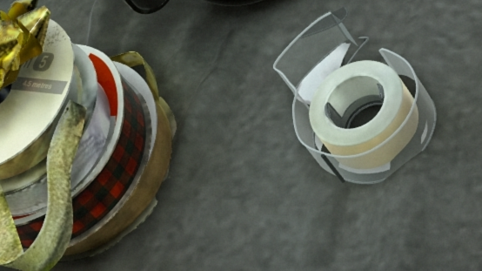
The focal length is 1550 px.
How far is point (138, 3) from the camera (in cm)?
75.0
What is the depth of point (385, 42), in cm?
70.8
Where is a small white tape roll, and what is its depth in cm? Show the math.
Pixel: (330, 105)
Opposite edges: (301, 141), (401, 57)
Size in pixels = sqrt((401 - 301)**2 + (141 - 57)**2) = 131 px
Real size ~ 5.7 cm
Distance = focal length * real size / size in pixels = 1550 * 5.7 / 131 = 67.4 cm
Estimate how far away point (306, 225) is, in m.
0.669
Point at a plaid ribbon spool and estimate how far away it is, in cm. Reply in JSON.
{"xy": [109, 182], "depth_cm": 68.8}
